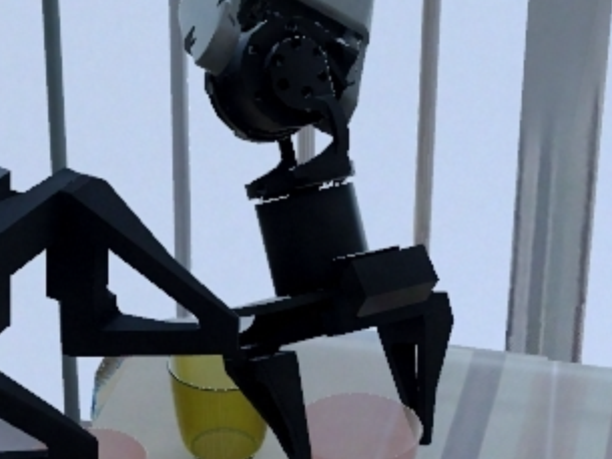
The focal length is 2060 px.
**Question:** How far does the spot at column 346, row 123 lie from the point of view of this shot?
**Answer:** 112.0 centimetres.

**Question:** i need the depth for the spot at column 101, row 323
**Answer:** 74.8 centimetres.

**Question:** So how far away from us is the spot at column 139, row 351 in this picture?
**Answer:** 73.8 centimetres.

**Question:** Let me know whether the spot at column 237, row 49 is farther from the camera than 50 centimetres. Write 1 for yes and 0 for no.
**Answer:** 1

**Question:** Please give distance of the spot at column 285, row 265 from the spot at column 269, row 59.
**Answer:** 11.3 centimetres.

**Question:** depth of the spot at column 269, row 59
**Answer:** 111.6 centimetres.

